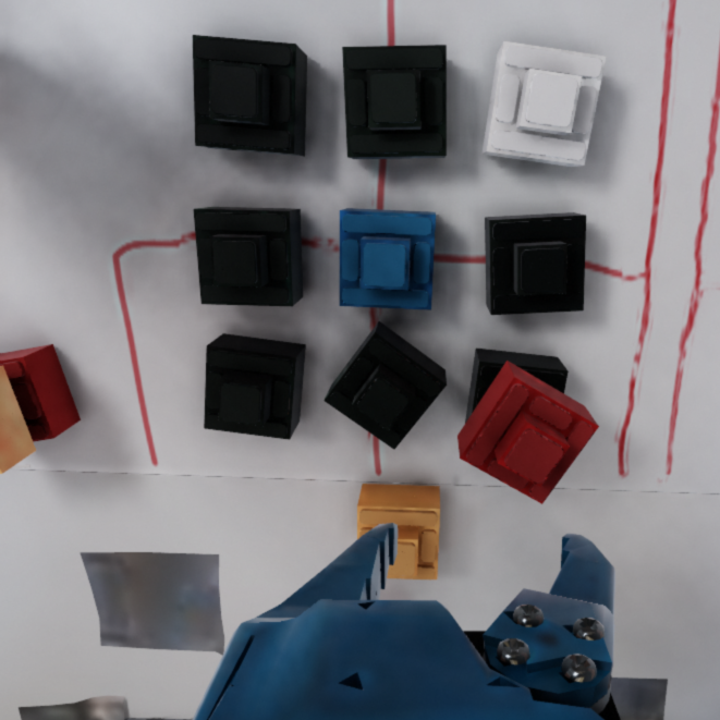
Operator: To line the hand up with the black block @ [388, 392], how far left or right, and how far up or down?
Robot: left 1.8 cm, then up 2.6 cm
Operator: How much does the wrist need to advance for the fingertips to be even with the black block @ [388, 392]?
Robot: 4.3 cm
Operator: Gripper pointing at the red block @ [503, 429] with under 5 cm of offset from its axis?
Robot: yes
Operator: distance from fingertips to the white block @ [554, 117]?
Robot: 12.5 cm
Operator: Test item: indicate whether the blue block @ [388, 246] is located left or right of the gripper.
Robot: left
Operator: Which way should I jog the tool to line it up with the spot at [14, 365], left or right?
Robot: left
